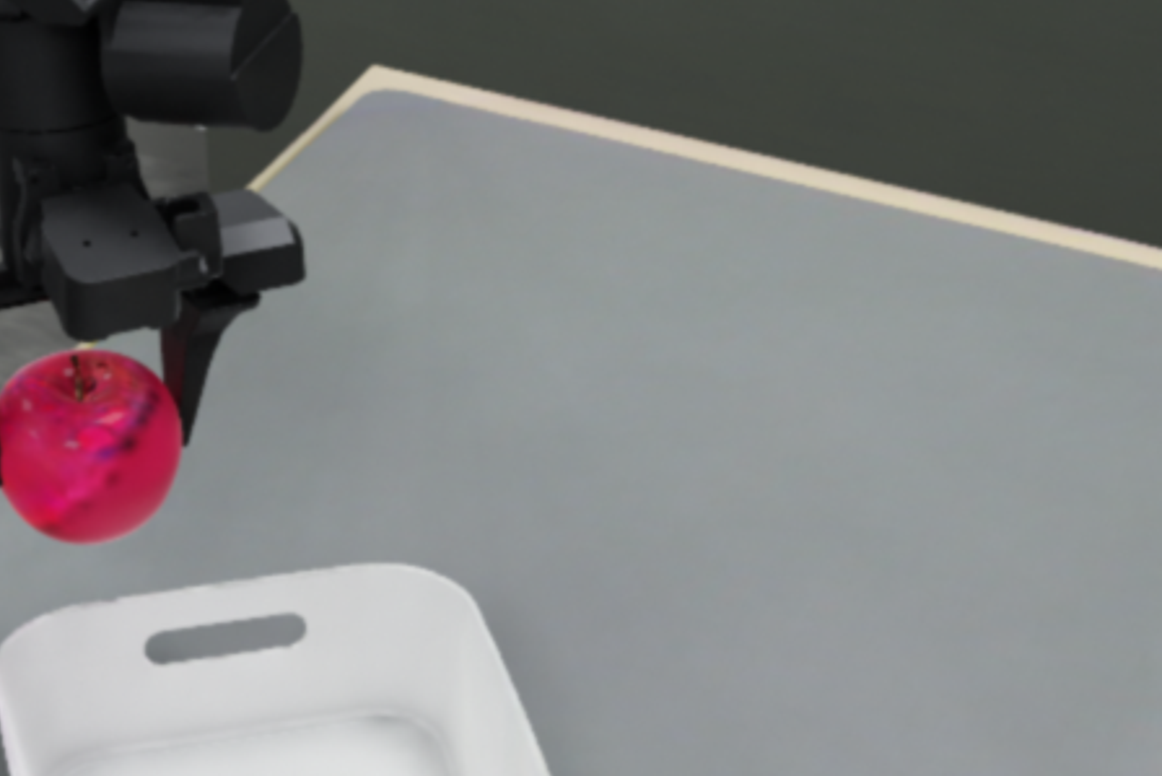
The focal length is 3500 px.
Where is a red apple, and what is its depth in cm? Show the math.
Position in the image: (125, 434)
Opposite edges: (78, 350), (103, 541)
Span in the image = sqrt((103 - 78)^2 + (541 - 350)^2) = 193 px
Real span ≈ 8.2 cm
Depth = focal length * real span / span in the image = 3500 * 8.2 / 193 = 148.7 cm
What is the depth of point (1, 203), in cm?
143.1
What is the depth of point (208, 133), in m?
3.249
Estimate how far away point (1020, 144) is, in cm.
284.4
